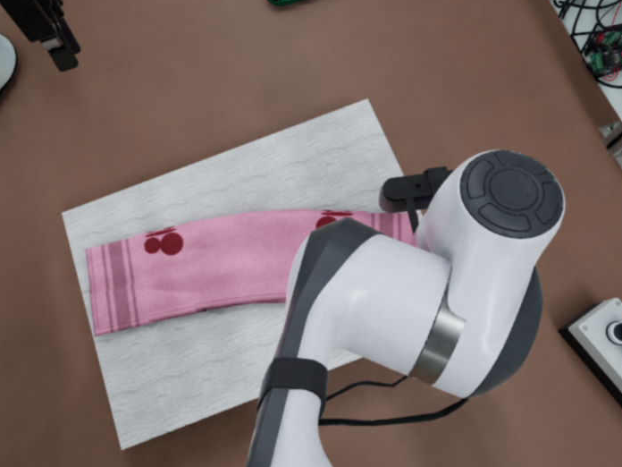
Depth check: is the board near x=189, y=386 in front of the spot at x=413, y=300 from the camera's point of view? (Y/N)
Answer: N
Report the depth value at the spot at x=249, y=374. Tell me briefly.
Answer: Approximately 692 millimeters.
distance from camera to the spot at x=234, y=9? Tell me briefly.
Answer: 945 millimeters, roughly.
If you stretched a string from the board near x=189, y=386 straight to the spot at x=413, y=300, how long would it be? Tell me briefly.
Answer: Looks like 440 millimeters.
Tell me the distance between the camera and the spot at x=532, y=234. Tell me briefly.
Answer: Maybe 336 millimeters.
